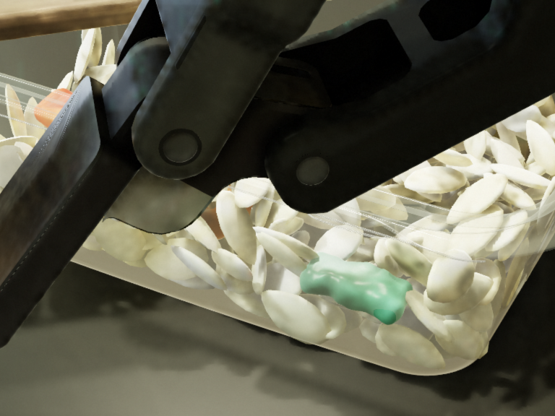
How far away from the viewer does the spot at pixel x=149, y=213 sit? [centimeters] 21.2
What's the distance to the spot at pixel x=243, y=334 from the camera position? [centimeters] 38.3
What's the depth of the spot at pixel x=11, y=226 in this frame? [centimeters] 21.8
Give me the depth of the spot at pixel x=338, y=396. [centimeters] 36.5
